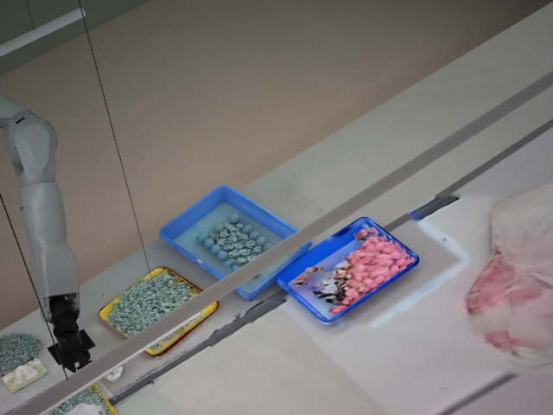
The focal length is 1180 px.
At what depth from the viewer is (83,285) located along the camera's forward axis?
3314 millimetres

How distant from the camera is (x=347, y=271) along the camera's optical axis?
320.8 centimetres

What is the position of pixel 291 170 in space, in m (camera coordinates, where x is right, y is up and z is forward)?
(0.046, 0.111, 3.568)

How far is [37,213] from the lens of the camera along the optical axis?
9.335 ft

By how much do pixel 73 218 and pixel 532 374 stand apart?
88.14 inches

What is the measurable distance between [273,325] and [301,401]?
26.3 centimetres

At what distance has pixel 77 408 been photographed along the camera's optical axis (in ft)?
9.787

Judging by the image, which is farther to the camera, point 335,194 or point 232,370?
point 335,194

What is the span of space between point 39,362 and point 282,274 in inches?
27.23

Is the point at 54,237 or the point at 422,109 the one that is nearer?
the point at 54,237

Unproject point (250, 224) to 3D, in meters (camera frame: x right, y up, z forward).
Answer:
(-0.076, -0.049, 3.418)

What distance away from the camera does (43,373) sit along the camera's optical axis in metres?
3.093

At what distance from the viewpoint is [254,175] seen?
15.378 feet

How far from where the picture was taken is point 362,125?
145.03 inches

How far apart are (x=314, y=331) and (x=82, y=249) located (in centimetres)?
162.2

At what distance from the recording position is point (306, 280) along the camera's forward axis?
127.47 inches

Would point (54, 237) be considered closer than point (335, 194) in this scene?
Yes

